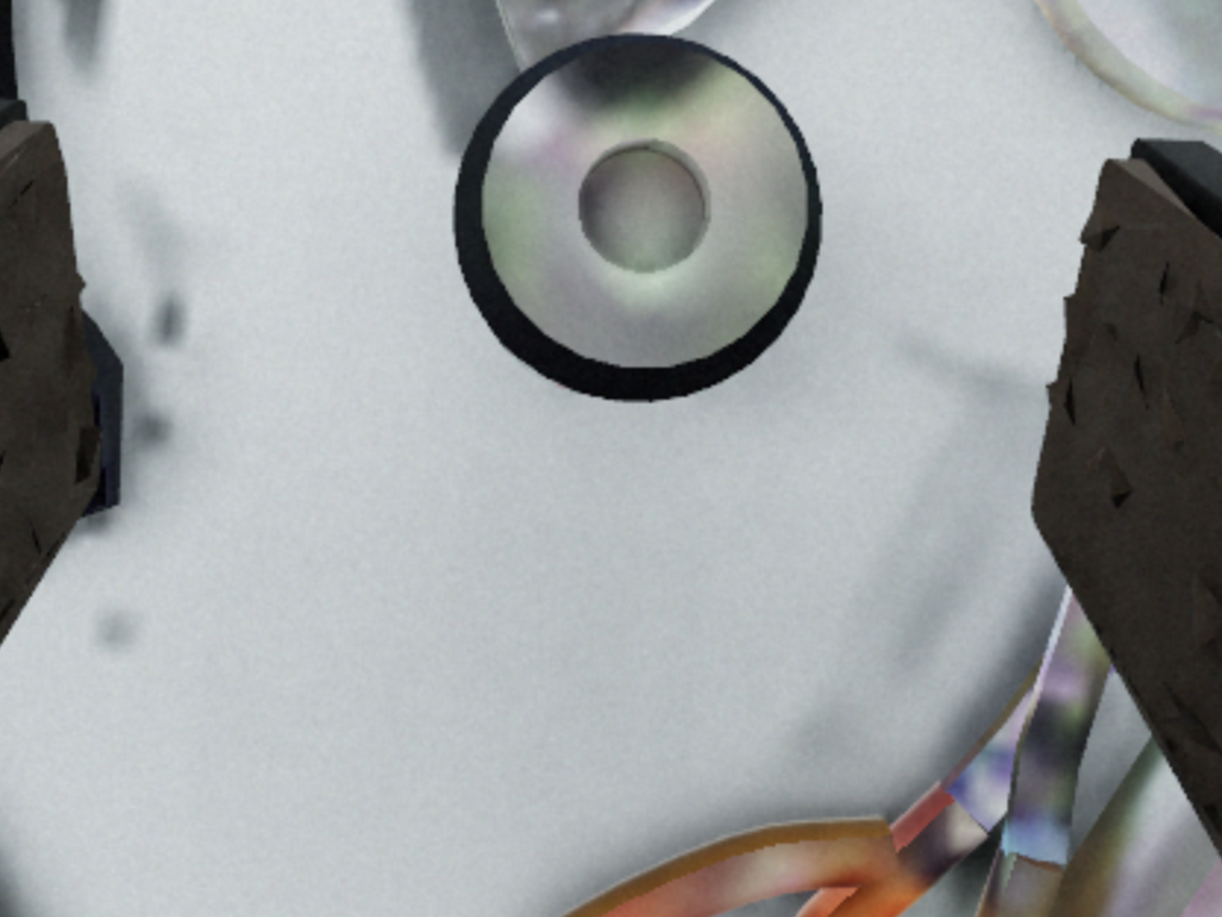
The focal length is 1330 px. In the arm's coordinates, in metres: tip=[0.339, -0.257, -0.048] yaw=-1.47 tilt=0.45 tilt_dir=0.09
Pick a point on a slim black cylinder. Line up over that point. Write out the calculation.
Slim black cylinder: pixel (624, 274)
Where the gripper would land: (566, 329)
Error right in the picture ≈ 0.004 m
Error up in the picture ≈ 0.005 m
Picture right, in the arm's axes = (cos(yaw), sin(yaw)) = (cos(-1.47), sin(-1.47)) = (0.101, -0.995)
Picture up, in the arm's axes = (-sin(yaw), cos(yaw)) = (0.995, 0.101)
Move = error right * picture right + error up * picture up = 0.004 * (0.101, -0.995) + 0.005 * (0.995, 0.101) = (0.005, -0.003) m
New position = tip + move = (0.339, -0.257) + (0.005, -0.003) = (0.344, -0.260) m
Length of the move = sqrt(0.005^2 + (-0.003)^2) = 0.006 m
Lined up before moving (within 0.02 m)? 0.006 < 0.02, so yes
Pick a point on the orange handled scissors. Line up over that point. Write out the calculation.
Orange handled scissors: pixel (1035, 748)
Where the gripper would land: (566, 329)
Error right in the picture ≈ 0.073 m
Error up in the picture ≈ -0.061 m
Picture right, in the arm's axes = (cos(yaw), sin(yaw)) = (cos(-1.47), sin(-1.47)) = (0.101, -0.995)
Picture up, in the arm's axes = (-sin(yaw), cos(yaw)) = (0.995, 0.101)
Move = error right * picture right + error up * picture up = 0.073 * (0.101, -0.995) + (-0.061) * (0.995, 0.101) = (-0.053, -0.079) m
New position = tip + move = (0.339, -0.257) + (-0.053, -0.079) = (0.286, -0.336) m
Length of the move = sqrt((-0.053)^2 + (-0.079)^2) = 0.095 m
Lined up before moving (within 0.02 m)? 0.095 >= 0.02, so no
